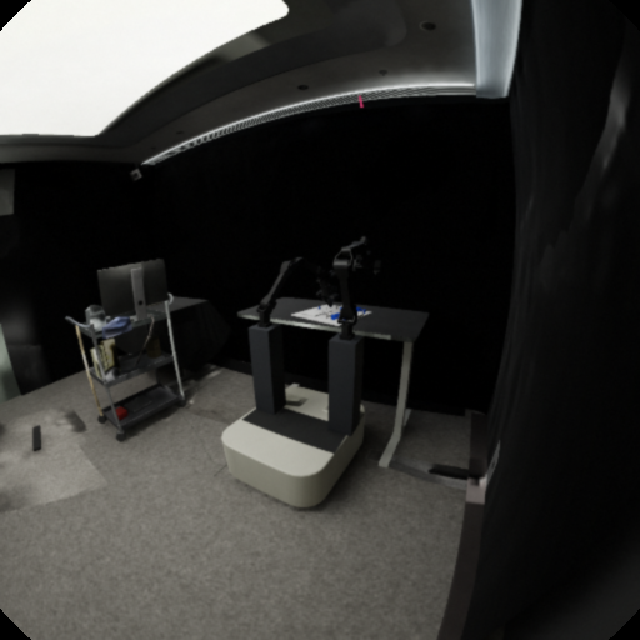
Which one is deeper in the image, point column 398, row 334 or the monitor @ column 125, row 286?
My answer is the monitor @ column 125, row 286.
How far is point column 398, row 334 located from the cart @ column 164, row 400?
My estimate is 1.94 m.
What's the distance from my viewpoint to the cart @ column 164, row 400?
Maybe 2.20 m.
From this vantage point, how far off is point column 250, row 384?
The depth is 2.75 m.
